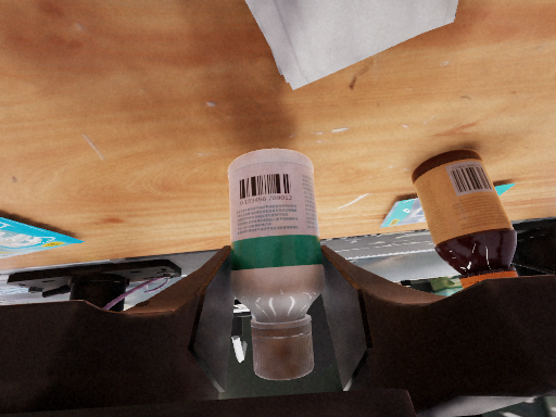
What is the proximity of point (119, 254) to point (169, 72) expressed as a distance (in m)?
0.278

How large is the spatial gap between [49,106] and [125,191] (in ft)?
0.261

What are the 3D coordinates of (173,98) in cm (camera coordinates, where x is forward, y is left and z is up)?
(12.1, 4.6, 4.9)

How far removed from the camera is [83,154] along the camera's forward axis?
150 millimetres

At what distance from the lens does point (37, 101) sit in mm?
115

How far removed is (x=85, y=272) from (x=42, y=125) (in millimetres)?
278

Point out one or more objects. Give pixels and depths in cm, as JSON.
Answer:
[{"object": "brown bottle", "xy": [447, 202], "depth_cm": 17.4}, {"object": "white bottle", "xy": [268, 281], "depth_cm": 11.2}, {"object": "blue printed packet", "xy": [17, 239], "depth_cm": 22.1}]

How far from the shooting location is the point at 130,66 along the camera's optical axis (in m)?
0.105

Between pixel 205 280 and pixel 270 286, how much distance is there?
0.093 ft

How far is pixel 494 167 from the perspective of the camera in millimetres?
216

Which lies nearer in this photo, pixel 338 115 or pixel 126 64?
pixel 126 64

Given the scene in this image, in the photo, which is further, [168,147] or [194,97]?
[168,147]

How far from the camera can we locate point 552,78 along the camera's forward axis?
0.440 feet

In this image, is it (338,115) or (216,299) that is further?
(338,115)

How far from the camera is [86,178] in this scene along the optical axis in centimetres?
17.1

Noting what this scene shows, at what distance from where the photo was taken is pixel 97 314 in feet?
0.122

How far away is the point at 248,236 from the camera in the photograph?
4.69 inches

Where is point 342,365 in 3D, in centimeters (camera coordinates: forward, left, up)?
(11.0, -2.6, -6.3)
